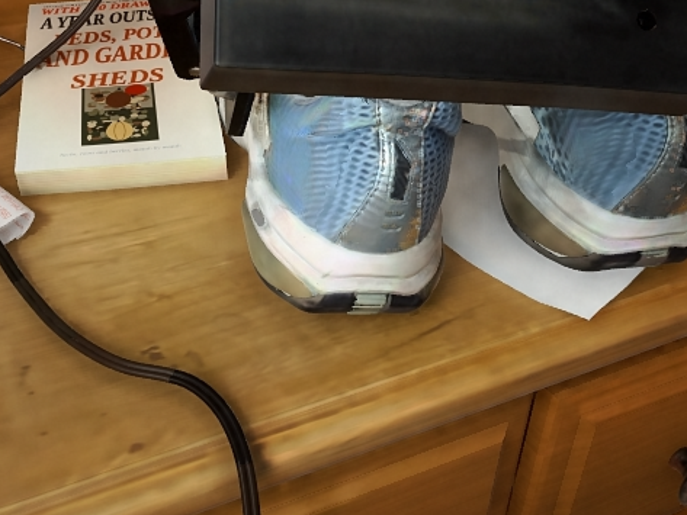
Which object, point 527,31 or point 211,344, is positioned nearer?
point 527,31

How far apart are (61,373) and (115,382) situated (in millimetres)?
23

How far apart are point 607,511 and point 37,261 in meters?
0.317

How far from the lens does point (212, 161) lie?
498mm

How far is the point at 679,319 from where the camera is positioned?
454 mm

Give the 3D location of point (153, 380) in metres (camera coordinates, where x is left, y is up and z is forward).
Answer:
(0.077, -0.050, 0.396)

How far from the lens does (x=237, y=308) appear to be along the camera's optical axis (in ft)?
1.418

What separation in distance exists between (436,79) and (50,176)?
11.76 inches

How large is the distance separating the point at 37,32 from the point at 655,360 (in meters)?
0.393

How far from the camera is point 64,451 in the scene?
36.5cm

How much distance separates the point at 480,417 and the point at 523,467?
2.53 inches

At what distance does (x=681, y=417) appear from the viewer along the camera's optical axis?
50.1 cm

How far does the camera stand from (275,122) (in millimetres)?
414

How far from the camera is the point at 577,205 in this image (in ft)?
1.449

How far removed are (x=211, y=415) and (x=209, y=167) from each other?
160mm

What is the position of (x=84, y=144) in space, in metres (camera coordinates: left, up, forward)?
(0.133, 0.058, 0.501)

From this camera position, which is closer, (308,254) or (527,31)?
(527,31)

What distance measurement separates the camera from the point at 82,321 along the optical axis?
0.420 m

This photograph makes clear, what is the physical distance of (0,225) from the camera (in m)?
0.447

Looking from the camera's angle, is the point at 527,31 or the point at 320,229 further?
the point at 320,229

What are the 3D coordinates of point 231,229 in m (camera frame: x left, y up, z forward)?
(0.054, 0.013, 0.476)
